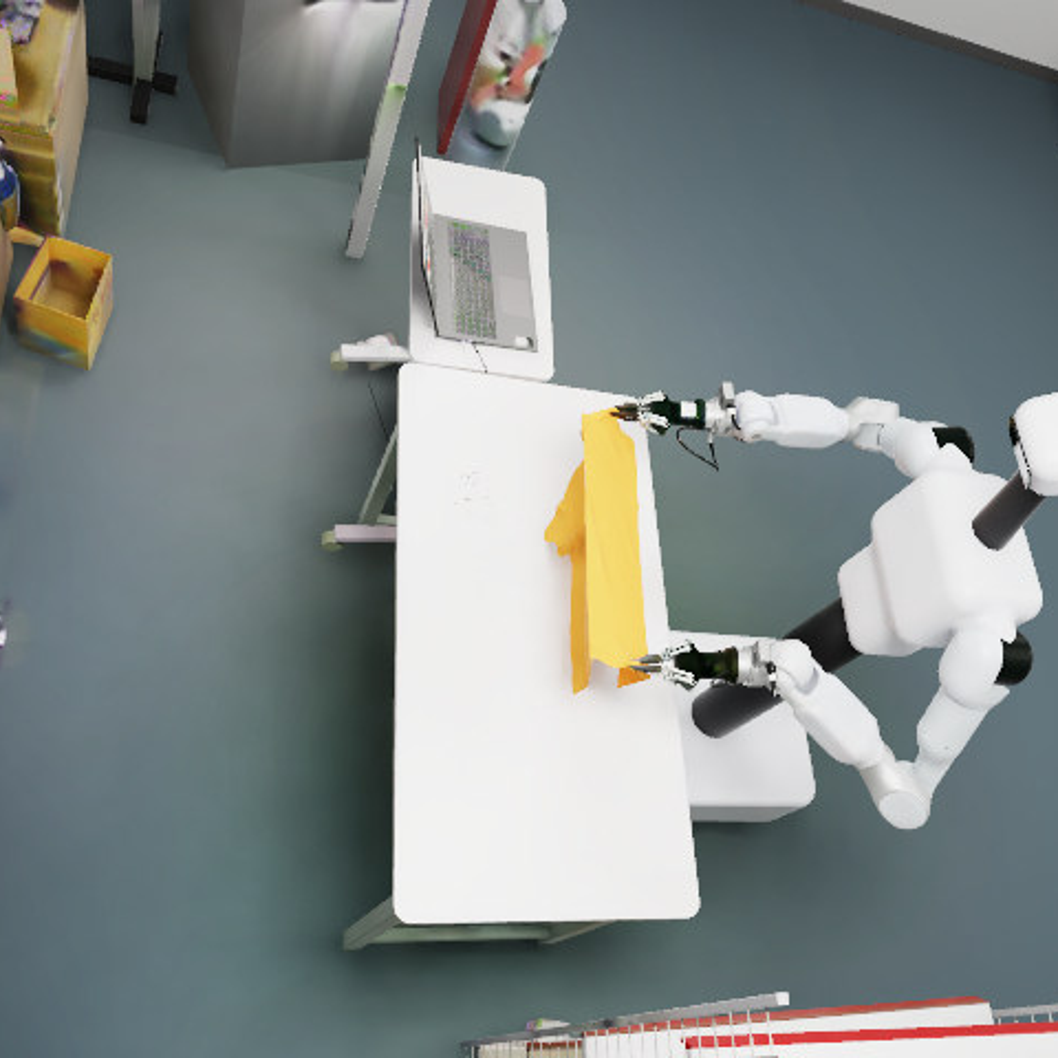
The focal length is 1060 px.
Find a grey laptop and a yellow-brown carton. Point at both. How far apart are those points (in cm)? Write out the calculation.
Grey laptop: at (481, 278), depth ≈ 256.5 cm
Yellow-brown carton: at (71, 325), depth ≈ 278.8 cm
Gap across the image ≈ 109.9 cm
Depth gap = 278.8 − 256.5 = 22.3 cm
Straight-line distance = √(gap across the image² + depth gap²) = √(109.9² + 22.3²) = 112.1 cm
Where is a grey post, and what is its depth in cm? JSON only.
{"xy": [389, 113], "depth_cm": 293.8}
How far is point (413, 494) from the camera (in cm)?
224.9
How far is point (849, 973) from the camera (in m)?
2.92
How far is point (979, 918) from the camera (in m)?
3.14
